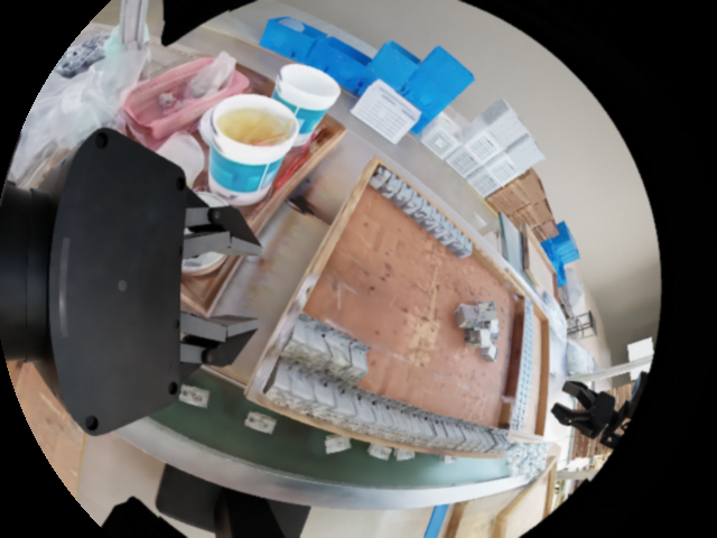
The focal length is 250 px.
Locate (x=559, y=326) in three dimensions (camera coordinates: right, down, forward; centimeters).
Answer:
(97.4, 27.9, 92.4)

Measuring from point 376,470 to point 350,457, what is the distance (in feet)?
0.220

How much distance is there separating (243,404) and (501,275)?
0.566 m

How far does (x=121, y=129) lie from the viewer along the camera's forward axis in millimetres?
248

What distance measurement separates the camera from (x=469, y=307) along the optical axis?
1.340ft

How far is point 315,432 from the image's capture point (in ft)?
1.113

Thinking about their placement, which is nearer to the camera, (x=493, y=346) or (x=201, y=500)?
(x=493, y=346)

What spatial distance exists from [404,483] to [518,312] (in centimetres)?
46.9

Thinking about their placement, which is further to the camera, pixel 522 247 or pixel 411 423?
pixel 522 247

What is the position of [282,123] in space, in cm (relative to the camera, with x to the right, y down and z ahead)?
(-11.3, -21.7, 32.1)

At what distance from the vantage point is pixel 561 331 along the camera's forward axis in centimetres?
91.6

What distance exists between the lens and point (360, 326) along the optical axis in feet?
1.051

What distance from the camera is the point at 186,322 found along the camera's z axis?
8.6 centimetres

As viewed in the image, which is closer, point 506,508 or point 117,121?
point 117,121

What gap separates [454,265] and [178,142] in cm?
53.2

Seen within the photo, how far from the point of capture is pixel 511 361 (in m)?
0.469

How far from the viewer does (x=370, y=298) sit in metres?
0.341
